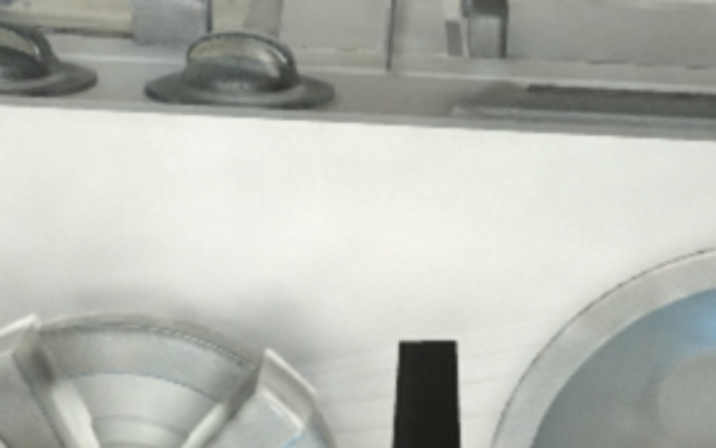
- camera range to the point at 497,380: 38.8 cm
- the point at 152,211 distance from viewpoint: 37.7 cm
- the point at 387,103 depth estimate: 41.2 cm
- depth of the point at 277,113: 37.3 cm
- viewer distance to the point at 21,144: 37.3 cm
- the point at 62,413 camera range: 38.0 cm
- the point at 8,369 depth from viewpoint: 36.6 cm
